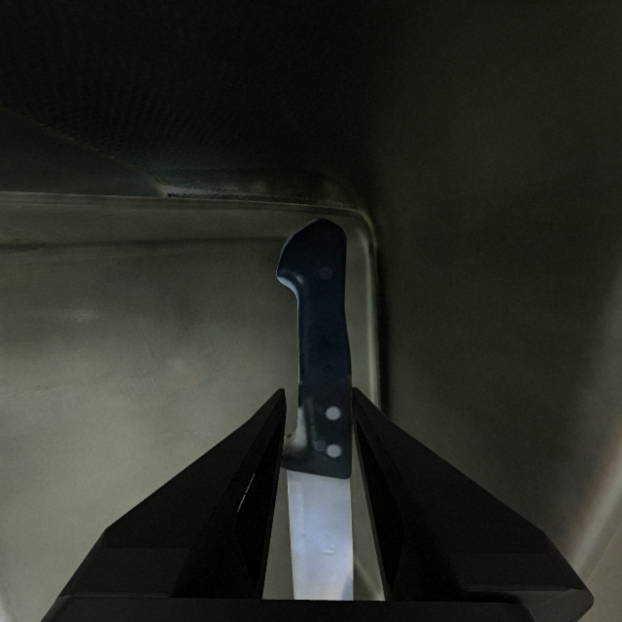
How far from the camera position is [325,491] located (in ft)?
0.381

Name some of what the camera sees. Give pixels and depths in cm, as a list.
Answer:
- kitchen knife [324,371]: 10.1 cm

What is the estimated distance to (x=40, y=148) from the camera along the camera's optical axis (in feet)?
0.323

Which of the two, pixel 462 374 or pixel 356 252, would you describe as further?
pixel 356 252

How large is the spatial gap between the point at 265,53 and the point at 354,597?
368 mm

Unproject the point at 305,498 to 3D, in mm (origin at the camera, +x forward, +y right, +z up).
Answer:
(117, -3, -106)

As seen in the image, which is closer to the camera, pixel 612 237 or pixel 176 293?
pixel 612 237

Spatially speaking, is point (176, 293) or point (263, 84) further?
point (176, 293)

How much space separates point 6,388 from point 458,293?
7.75 inches

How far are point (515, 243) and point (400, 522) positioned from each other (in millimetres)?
99

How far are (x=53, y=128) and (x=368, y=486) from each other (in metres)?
0.193

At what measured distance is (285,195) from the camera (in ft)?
0.504

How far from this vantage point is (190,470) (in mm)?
52

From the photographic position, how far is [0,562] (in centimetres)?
9.3

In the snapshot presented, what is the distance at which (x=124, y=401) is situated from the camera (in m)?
0.110

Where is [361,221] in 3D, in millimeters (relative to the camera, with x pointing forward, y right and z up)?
(132, 32, 58)

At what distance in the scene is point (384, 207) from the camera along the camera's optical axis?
122 mm

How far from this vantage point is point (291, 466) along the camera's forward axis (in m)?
0.108
